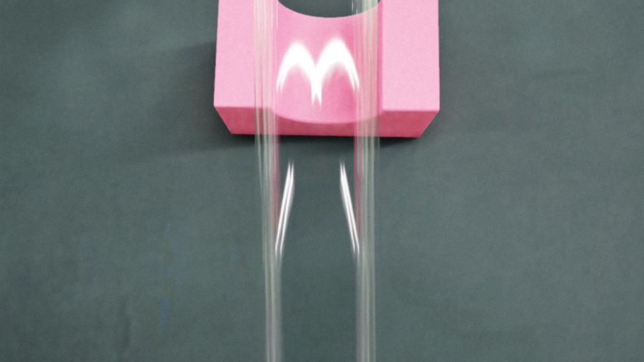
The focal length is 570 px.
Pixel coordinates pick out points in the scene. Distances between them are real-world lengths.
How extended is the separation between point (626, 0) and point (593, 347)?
14.5 cm

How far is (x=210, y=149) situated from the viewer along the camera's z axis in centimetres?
23.0

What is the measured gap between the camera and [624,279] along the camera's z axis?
0.223 metres

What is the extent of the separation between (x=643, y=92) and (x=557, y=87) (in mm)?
35

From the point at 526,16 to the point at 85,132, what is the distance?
0.190 m

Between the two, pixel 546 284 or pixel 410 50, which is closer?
pixel 410 50

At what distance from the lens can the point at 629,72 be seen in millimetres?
236

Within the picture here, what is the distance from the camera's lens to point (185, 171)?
0.229 metres

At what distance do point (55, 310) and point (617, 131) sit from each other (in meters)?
0.236

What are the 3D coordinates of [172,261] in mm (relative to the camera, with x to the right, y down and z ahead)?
(-59, 32, 223)

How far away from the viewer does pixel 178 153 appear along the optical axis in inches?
9.06

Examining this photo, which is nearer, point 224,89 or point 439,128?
point 224,89

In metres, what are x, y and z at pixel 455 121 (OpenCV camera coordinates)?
(0.055, -0.024, 0.233)

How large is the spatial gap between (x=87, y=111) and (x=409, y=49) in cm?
13.3

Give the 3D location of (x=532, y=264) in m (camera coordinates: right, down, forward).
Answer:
(0.083, 0.033, 0.224)

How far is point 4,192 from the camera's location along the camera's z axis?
227mm

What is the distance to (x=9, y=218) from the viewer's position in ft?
0.741

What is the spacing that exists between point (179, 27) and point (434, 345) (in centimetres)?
16.6

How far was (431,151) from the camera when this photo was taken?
0.231m

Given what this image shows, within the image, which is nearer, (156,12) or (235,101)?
(235,101)

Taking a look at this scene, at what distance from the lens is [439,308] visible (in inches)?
8.69
